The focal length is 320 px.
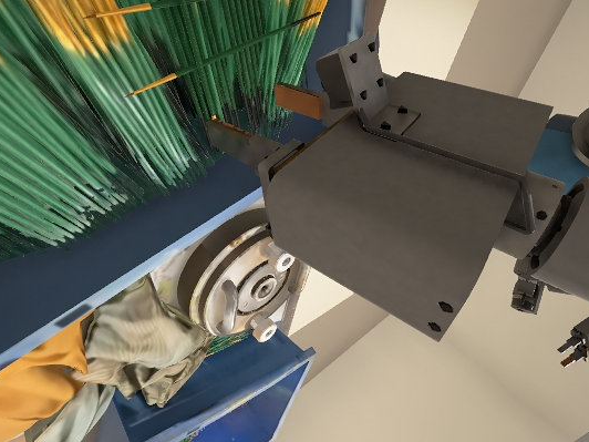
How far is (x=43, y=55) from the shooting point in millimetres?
195

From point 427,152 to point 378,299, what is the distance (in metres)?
0.066

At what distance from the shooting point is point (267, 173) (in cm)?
14.2

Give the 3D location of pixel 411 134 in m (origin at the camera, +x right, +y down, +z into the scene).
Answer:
(0.054, -0.040, 0.144)

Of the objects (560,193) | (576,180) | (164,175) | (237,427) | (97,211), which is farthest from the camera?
(237,427)

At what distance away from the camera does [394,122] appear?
0.487 ft

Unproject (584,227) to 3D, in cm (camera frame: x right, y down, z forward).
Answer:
(10.4, 0.2, 10.9)

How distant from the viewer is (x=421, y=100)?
16.6cm

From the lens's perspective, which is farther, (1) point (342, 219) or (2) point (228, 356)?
(2) point (228, 356)

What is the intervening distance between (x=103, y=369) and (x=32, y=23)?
0.332 meters

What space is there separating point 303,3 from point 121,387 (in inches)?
18.98

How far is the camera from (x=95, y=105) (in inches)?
8.52

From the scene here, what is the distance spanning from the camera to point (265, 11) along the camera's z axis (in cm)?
26.3

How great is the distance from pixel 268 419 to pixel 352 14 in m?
0.919

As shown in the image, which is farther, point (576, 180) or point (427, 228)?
point (576, 180)

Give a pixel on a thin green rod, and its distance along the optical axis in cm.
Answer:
[240,47], 24.7 cm

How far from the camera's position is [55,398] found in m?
0.342

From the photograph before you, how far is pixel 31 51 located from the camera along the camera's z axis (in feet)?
0.622
